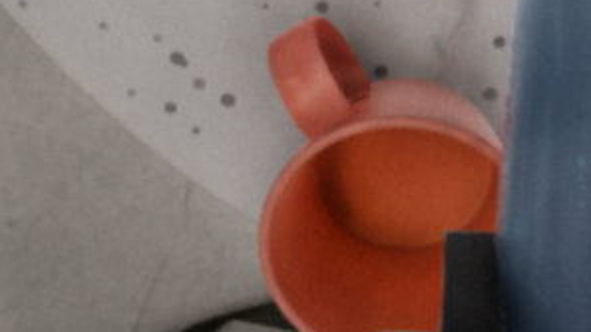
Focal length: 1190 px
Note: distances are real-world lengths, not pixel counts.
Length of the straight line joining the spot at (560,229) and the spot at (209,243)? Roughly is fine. roughly 0.82 m
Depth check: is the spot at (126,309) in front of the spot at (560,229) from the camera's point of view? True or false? false
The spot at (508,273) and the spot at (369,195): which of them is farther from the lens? the spot at (369,195)
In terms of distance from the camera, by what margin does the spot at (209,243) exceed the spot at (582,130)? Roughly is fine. roughly 0.81 m
